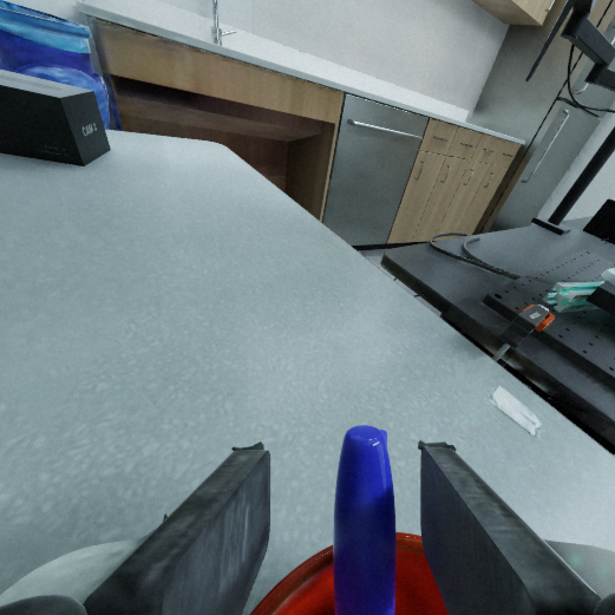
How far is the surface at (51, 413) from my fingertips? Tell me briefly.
Distance from the fingertips to the surface at (51, 413): 0.183 metres.

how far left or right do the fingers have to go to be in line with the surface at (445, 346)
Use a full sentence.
Compared with the fingertips, the surface at (445, 346) sits off to the side by 0.100 metres to the right.

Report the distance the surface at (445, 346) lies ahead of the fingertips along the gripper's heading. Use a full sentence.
For the fingertips to be even with the surface at (445, 346), the arm must advance 0.208 metres.

